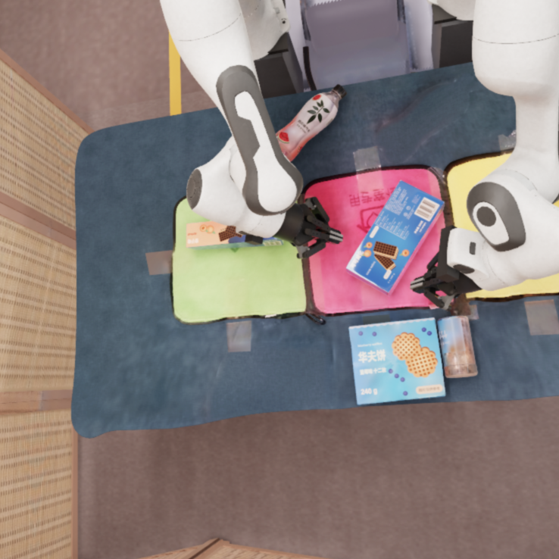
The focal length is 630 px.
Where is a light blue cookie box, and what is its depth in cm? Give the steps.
Position in the image: (410, 353)
Opposite edges: (353, 366), (440, 356)
Span in the image = sqrt((440 - 353)^2 + (366 - 356)^2) = 88 px
Real span: about 16.4 cm
Depth = focal length * real span / span in the image = 630 * 16.4 / 88 = 117.4 cm
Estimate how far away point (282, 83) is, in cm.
162.1
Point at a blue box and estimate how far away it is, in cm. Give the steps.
Position in the image: (396, 237)
Opposite edges: (366, 283), (423, 191)
Span in the image = sqrt((423 - 366)^2 + (283 - 191)^2) = 108 px
Real span: about 21.8 cm
Depth = focal length * real span / span in the image = 630 * 21.8 / 108 = 127.2 cm
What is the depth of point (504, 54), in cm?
81.5
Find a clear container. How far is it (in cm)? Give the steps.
Position in the image: (454, 328)
Opposite edges: (451, 316), (459, 364)
Span in the image = sqrt((459 - 451)^2 + (364 - 316)^2) = 49 px
Real span: about 9.0 cm
Depth = focal length * real span / span in the image = 630 * 9.0 / 49 = 115.7 cm
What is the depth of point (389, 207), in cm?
128.1
